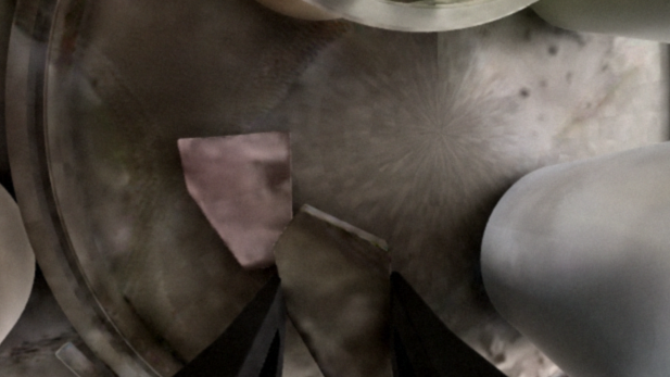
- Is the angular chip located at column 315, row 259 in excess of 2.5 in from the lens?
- yep
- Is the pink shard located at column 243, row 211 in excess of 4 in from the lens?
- yep
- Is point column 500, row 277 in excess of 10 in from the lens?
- nope
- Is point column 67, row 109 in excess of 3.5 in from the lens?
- yep
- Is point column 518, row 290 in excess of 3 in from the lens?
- yep
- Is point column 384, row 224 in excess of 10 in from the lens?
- nope
